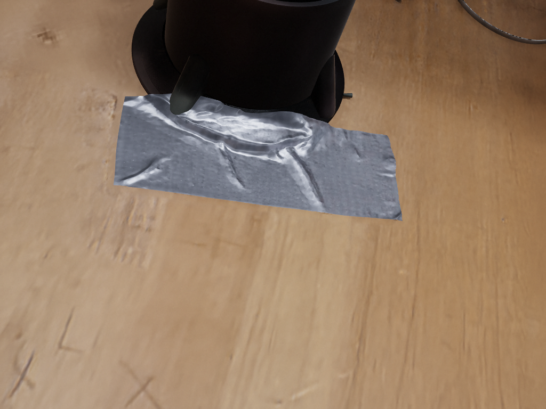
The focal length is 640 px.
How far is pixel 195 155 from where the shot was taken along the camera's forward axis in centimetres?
27.2

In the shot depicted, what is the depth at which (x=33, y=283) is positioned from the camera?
0.23 m

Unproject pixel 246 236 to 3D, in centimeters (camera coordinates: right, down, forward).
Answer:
(-1.1, 1.3, 25.7)

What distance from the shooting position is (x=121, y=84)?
0.930 ft

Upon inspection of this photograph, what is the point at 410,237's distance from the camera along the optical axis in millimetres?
278

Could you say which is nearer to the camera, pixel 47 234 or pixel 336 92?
pixel 47 234

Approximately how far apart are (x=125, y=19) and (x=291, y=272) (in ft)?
0.49

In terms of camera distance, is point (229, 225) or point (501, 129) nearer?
point (229, 225)

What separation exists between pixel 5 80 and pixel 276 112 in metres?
0.12

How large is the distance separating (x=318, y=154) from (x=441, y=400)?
4.62 inches

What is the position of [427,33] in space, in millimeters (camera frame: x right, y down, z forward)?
(87, -97, 360)

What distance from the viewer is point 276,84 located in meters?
0.27

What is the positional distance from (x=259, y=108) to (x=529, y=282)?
0.14 m

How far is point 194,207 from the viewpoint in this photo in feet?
0.85

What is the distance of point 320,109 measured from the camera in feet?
0.97

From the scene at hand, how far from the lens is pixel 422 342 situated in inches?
9.89

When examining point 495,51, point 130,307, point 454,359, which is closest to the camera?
point 130,307
